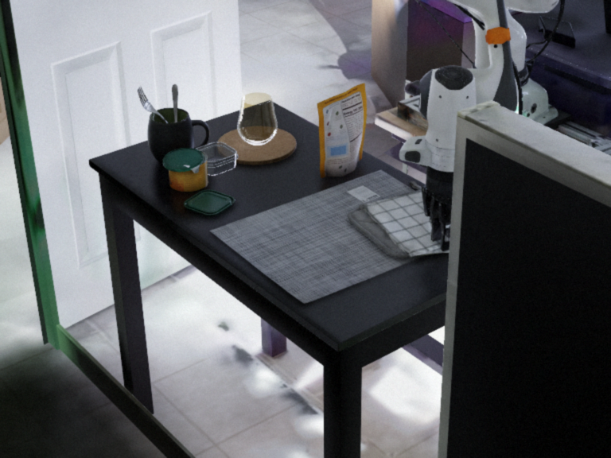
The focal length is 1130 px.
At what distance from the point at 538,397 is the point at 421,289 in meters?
0.39

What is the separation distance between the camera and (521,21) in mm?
2910

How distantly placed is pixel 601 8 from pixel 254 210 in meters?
1.21

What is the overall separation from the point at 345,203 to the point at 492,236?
26.49 inches

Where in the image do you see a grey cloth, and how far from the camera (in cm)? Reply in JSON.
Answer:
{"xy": [376, 236], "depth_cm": 223.9}

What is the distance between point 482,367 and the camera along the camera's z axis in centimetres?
186.4

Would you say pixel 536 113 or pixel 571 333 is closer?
pixel 571 333

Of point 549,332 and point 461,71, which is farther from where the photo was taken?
point 461,71

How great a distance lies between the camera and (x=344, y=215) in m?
2.33

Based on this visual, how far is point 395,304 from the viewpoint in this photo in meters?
2.06

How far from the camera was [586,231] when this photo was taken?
1.57 meters

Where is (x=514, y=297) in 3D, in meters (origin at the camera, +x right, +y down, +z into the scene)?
(0.321, 0.106, 1.742)

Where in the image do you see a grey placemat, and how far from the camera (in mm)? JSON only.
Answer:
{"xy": [317, 265], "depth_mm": 2168}

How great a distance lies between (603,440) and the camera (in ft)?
5.54

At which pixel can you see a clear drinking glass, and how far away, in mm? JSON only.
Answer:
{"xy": [262, 114], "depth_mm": 2539}

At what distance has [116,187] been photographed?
253.6 centimetres

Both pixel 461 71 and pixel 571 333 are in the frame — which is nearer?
pixel 571 333

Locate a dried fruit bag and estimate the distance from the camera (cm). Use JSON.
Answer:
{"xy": [348, 138], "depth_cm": 243.8}

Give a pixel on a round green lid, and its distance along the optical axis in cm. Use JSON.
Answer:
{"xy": [195, 158], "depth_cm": 241.9}

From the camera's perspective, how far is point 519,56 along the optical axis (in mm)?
2492

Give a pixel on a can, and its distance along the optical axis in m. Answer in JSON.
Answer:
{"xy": [193, 176], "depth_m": 2.413}

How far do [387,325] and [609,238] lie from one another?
1.868 feet

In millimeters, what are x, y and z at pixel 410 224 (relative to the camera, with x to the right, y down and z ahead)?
(209, -9, 2266)
